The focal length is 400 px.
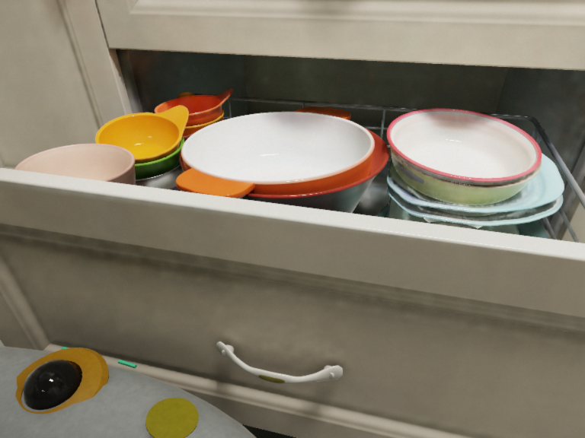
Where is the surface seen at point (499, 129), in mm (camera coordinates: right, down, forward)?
(279, -121, 543)

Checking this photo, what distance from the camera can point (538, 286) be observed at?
0.26 m

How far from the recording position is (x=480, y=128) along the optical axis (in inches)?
22.03

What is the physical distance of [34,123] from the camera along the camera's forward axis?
72.3cm

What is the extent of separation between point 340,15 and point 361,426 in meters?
0.47

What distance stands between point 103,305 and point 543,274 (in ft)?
1.23

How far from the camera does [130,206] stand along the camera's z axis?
0.30 meters

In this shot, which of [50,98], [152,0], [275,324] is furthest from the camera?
[50,98]

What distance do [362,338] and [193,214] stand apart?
170 millimetres

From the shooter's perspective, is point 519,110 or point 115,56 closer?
point 115,56

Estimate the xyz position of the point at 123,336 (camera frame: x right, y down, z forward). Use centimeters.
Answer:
(-17.5, 12.2, 41.7)

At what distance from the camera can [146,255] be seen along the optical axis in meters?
0.33

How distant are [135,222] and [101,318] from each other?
15.7 centimetres

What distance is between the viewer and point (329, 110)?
24.83 inches

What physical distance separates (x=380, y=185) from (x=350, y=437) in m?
0.42

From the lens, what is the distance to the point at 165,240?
31.4cm

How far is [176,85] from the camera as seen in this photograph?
2.519ft

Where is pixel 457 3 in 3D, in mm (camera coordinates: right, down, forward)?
(191, -250, 466)

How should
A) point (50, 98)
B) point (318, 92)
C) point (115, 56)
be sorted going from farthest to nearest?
1. point (318, 92)
2. point (50, 98)
3. point (115, 56)

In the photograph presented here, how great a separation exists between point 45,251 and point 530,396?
1.426 ft

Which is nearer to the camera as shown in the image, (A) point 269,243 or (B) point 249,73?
(A) point 269,243

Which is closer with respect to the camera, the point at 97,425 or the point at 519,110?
the point at 97,425

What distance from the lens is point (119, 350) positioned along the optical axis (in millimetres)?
436
